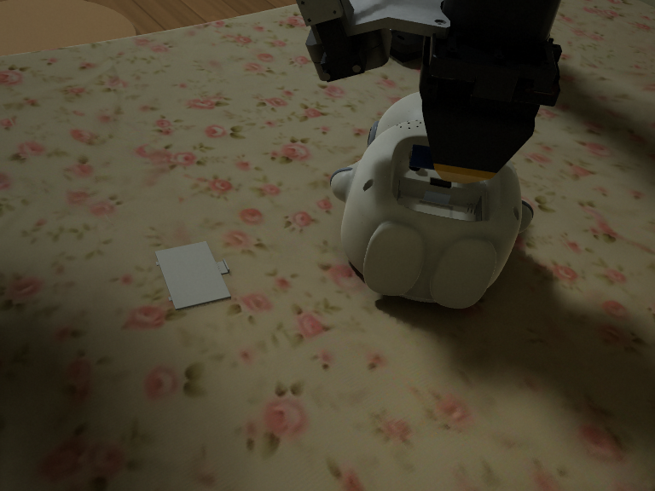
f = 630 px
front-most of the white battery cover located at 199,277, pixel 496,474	pixel 496,474
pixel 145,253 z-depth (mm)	433
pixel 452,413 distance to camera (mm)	368
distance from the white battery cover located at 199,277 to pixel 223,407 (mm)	101
